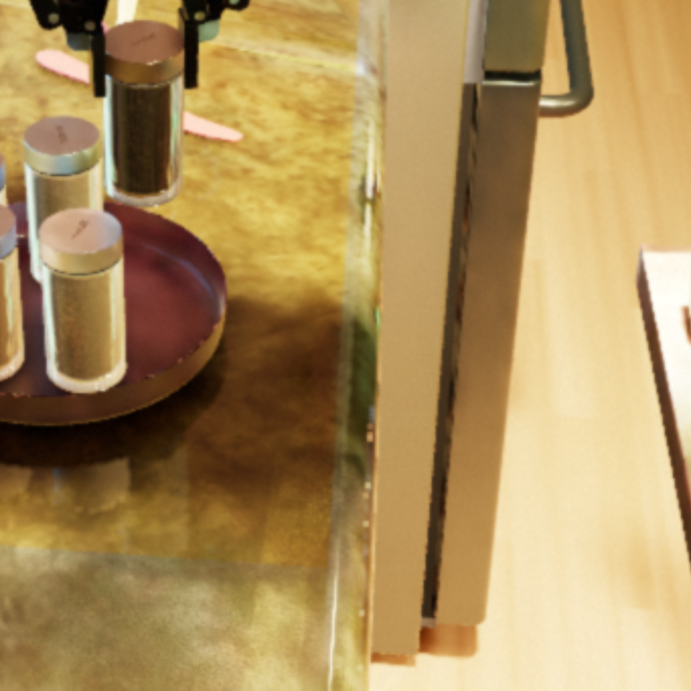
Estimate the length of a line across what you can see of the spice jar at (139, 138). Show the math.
Physical span: about 4.2 cm
Edges: (103, 138), (183, 138)
Span in the image = 183 - 103 = 80 px
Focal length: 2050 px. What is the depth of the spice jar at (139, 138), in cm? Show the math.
Depth = focal length * physical span / span in the image = 2050 * 4.2 / 80 = 107.6 cm
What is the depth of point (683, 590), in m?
2.248
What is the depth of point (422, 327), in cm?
191.3
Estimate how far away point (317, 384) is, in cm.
110.1
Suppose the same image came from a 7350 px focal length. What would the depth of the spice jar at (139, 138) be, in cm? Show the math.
Depth = focal length * physical span / span in the image = 7350 * 4.2 / 80 = 385.9 cm
